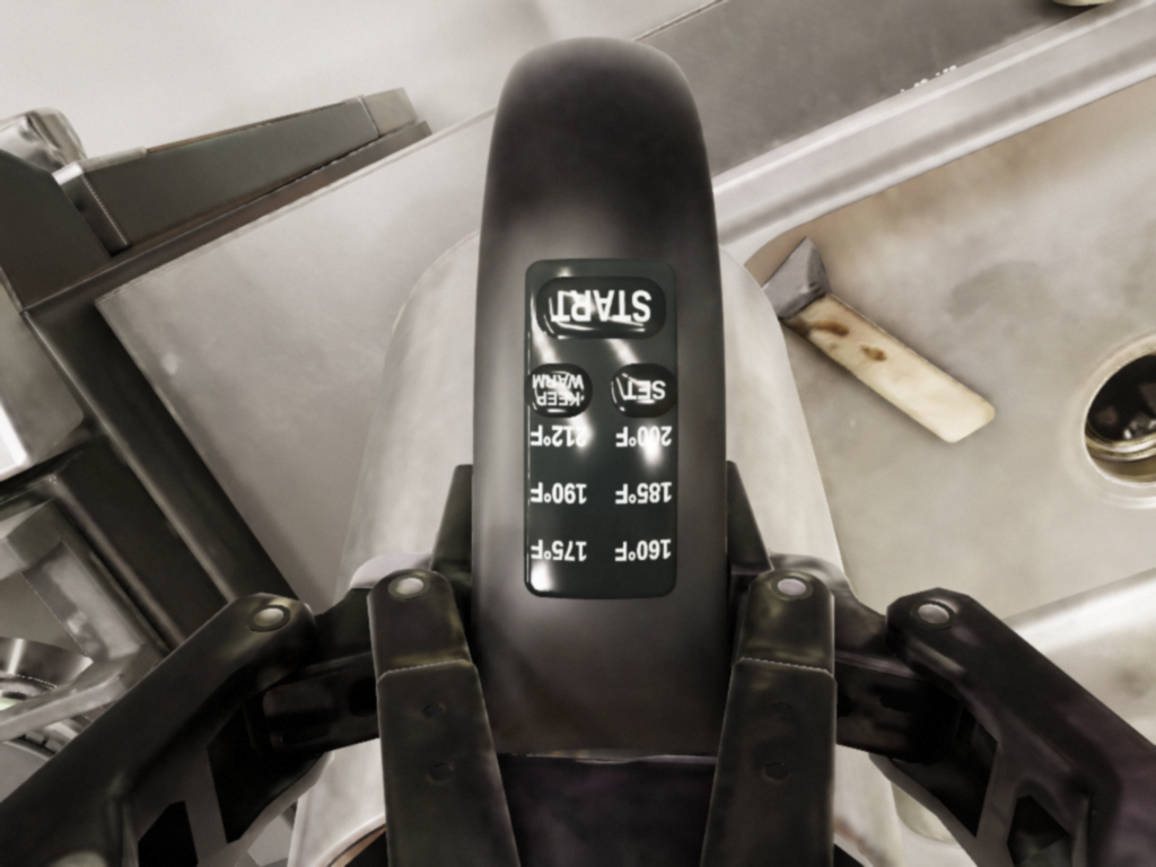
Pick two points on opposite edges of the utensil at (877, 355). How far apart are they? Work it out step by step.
Physical size ≈ 15.0 cm
Edge pixels: (779, 266), (966, 436)
Size in the image = √((966 - 779)² + (436 - 266)²) = 253 px
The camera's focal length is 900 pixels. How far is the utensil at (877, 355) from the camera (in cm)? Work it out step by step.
Depth = focal length · physical size / size in the image = 900 · 15.0 / 253 = 53.4 cm
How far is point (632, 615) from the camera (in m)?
0.132
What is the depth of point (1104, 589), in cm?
57.6
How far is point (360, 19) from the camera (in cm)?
111.5
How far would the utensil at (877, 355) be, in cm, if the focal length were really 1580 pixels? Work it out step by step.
Depth = focal length · physical size / size in the image = 1580 · 15.0 / 253 = 93.7 cm
